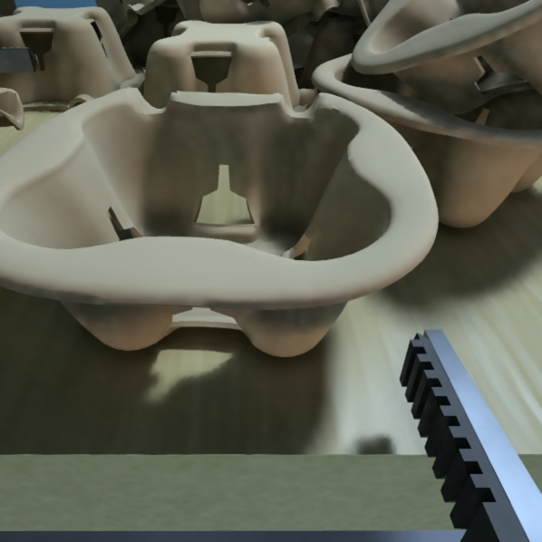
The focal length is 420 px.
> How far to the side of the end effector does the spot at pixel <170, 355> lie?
Close to 10 mm to the left.
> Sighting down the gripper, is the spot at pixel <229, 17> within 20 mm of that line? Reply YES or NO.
NO
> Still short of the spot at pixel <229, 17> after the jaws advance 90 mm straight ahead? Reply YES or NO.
YES
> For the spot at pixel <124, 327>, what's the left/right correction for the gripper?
Looks like 18 mm to the left.
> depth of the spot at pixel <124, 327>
The depth is 102 mm.
